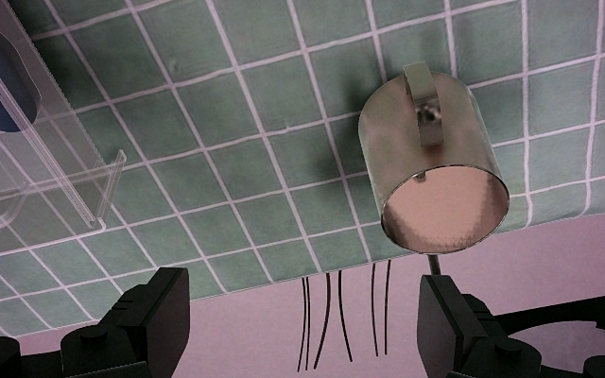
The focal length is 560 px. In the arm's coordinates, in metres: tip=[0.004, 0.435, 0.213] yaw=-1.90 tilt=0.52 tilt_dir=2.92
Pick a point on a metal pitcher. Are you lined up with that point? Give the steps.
Metal pitcher: pixel (453, 168)
Where the gripper would land: (293, 3)
Gap right in the image: about 0.098 m
Gap up in the image: about -0.099 m
Image right, in the arm's axes = (cos(yaw), sin(yaw)) = (cos(-1.90), sin(-1.90)) = (-0.323, -0.946)
Image up, in the arm's axes = (-sin(yaw), cos(yaw)) = (0.946, -0.323)
Move = gap right * image right + gap up * image up = 0.098 * (-0.323, -0.946) + (-0.099) * (0.946, -0.323) = (-0.125, -0.061) m
Goal = tip + move = (0.004, 0.435) + (-0.125, -0.061) = (-0.121, 0.374) m
Length of the move = sqrt((-0.125)^2 + (-0.061)^2) = 0.139 m
Lined up (within 0.02 m)? 0.139 >= 0.02, so no
